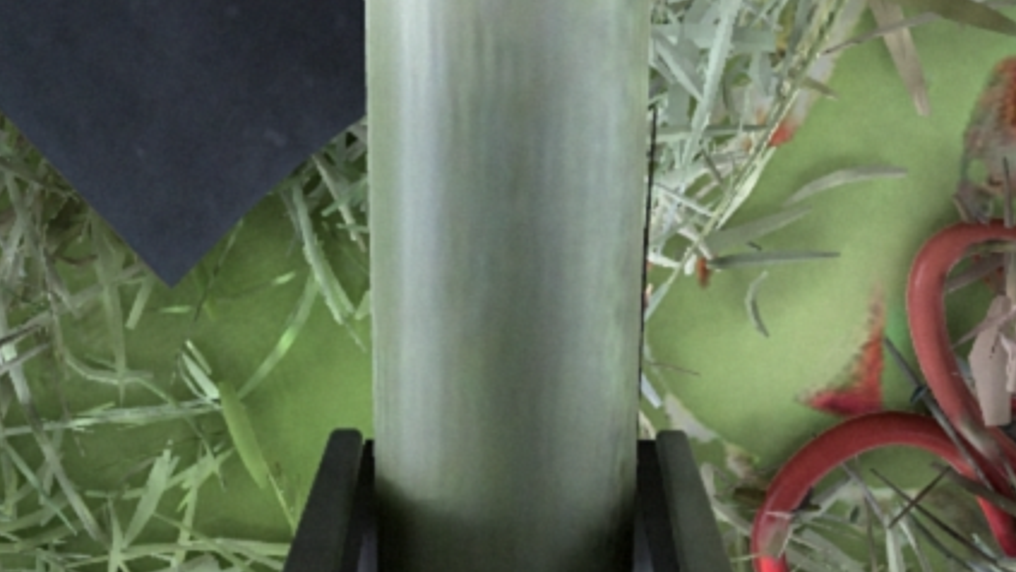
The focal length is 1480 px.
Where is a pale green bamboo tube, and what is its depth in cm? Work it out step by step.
Position in the image: (462, 183)
Opposite edges: (370, 231), (648, 228)
Apparent size = sqrt((648 - 370)^2 + (231 - 228)^2) = 278 px
Physical size ≈ 3.2 cm
Depth = focal length * physical size / apparent size = 1480 * 3.2 / 278 = 17.0 cm
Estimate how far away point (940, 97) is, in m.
0.28
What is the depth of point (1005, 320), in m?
0.28
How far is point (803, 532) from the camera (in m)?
0.31
